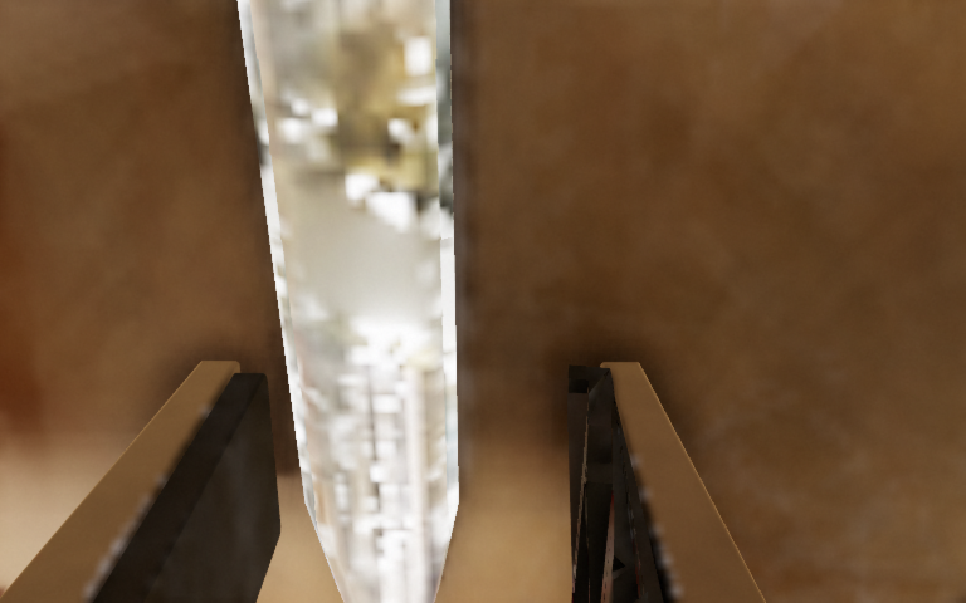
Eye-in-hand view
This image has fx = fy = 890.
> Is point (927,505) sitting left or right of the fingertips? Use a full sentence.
With the gripper as reference, point (927,505) sits to the right.
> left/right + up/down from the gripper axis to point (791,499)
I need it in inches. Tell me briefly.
It's 1.7 inches to the right and 0.5 inches down.
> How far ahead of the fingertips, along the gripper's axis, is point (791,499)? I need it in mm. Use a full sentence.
The gripper's remaining advance to be level with point (791,499) is 11 millimetres.
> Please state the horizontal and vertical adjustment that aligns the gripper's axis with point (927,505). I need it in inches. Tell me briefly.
You'd move 2.3 inches to the right and 0.5 inches down.
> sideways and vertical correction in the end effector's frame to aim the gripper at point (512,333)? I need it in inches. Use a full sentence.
It's 0.4 inches to the right and 0.4 inches up in the gripper's frame.
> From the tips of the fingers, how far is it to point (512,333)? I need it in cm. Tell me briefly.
The distance separating point (512,333) from the fingertips is 1.6 centimetres.
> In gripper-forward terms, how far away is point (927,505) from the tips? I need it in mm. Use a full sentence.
The fingertips would draw even with point (927,505) after a forward move of 11 millimetres.
